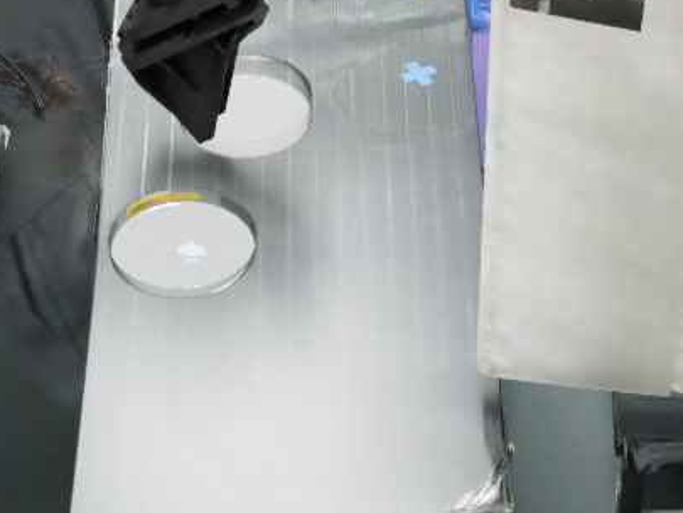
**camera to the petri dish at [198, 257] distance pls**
Approximately 1.69 metres

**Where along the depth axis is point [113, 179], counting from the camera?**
Approximately 1.75 metres

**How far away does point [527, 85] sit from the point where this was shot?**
Approximately 1.41 metres

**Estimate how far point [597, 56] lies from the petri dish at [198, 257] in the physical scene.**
Approximately 0.39 metres

